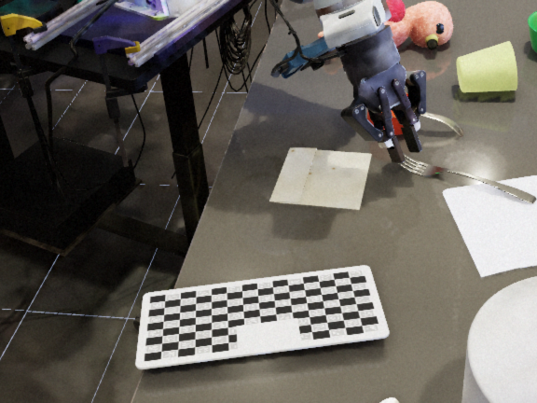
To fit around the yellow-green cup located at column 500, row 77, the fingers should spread 3.5 in.
